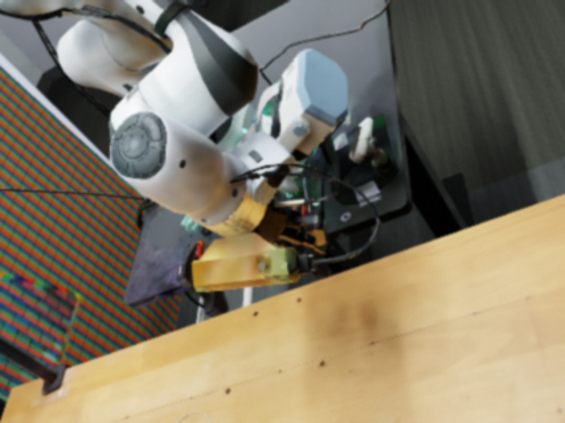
Prompt: What's the length of the vector from point (228,136) to the white headset at (310,95)? Give it in centimeters. Digits only.
Response: 23.7

Prompt: Now determine: the white headset at (310,95) or point (319,161), which is farther from the camera?
Response: point (319,161)

Prompt: Is point (349,312) more distant from the camera than 200 cm?
Response: No.

Prompt: Given point (523,171) and point (297,378), return the one closer to the camera.
Response: point (297,378)

Prompt: Determine the distance from point (319,161) to point (162,213). Give it in centimeters. Digits only.
Response: 40.0

